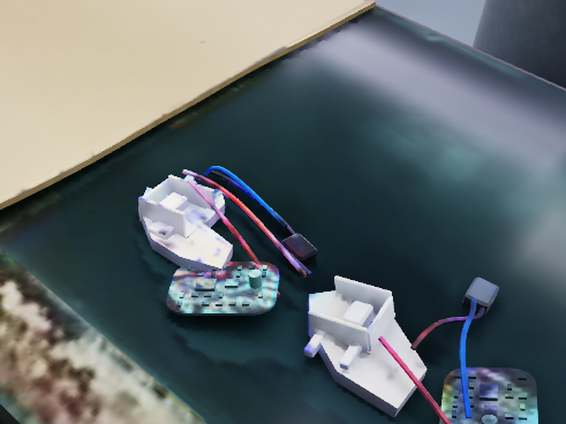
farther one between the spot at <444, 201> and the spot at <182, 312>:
the spot at <444, 201>
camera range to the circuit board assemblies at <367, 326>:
35 centimeters
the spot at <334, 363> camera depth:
33 centimeters
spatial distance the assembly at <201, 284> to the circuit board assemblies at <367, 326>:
8 centimeters
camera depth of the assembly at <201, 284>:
36 centimeters
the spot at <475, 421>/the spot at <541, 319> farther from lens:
the spot at <541, 319>
